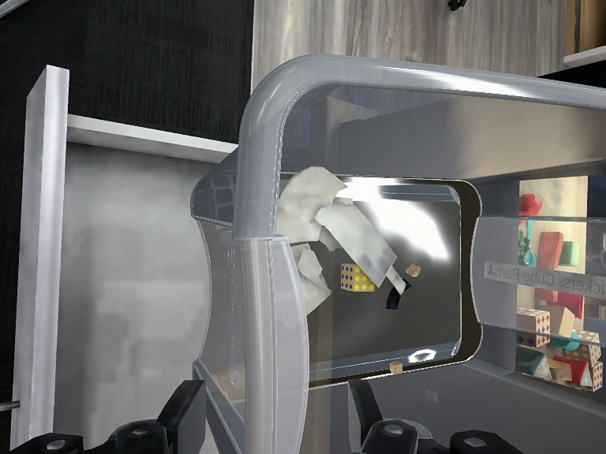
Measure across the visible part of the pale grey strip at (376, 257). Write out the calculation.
Actual size ≈ 13.0 cm
Opposite edges: (327, 204), (404, 288)
Size in the image = √((404 - 327)² + (288 - 204)²) = 114 px
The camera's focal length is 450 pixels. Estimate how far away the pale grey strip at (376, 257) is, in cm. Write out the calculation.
Distance from the camera = focal length × actual size / size in the image = 450 × 13.0 / 114 = 51.3 cm
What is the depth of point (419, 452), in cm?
11.3
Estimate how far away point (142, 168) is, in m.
0.574
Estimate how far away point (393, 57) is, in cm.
191.9
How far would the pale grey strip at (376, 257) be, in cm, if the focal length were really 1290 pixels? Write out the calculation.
Distance from the camera = focal length × actual size / size in the image = 1290 × 13.0 / 114 = 147.1 cm
